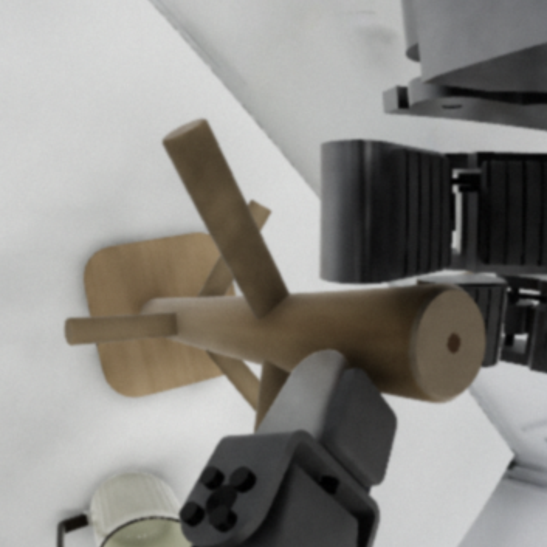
Input: How much distance separates the camera from the wooden mug rack at 428,335, in mm? Tell me briefly.
Output: I'd say 78 mm.
Input: How far from the camera would you say the spot at pixel 406,185 is, in mm? Tell me briefly.
Output: The camera is 67 mm from the spot at pixel 406,185.
Input: Estimate the distance from the camera to the spot at pixel 262,177. In mm, please. Tell me briefly.
Output: Somewhere near 413 mm.
Input: What is the distance between the camera and the spot at pixel 158,22, in mm? Tell me briefly.
Output: It's roughly 372 mm from the lens.
Input: How far off is the spot at pixel 332,507 from whoever took this picture, in mm? Tell me briefly.
Output: Close to 70 mm.
Input: Please identify which of the spot at pixel 301,414 and the spot at pixel 244,192 is nearest the camera. Tell me briefly.
Output: The spot at pixel 301,414 is closest.
Input: Camera distance of the spot at pixel 96,247, in mm? Tell me briefly.
Output: 344 mm from the camera.
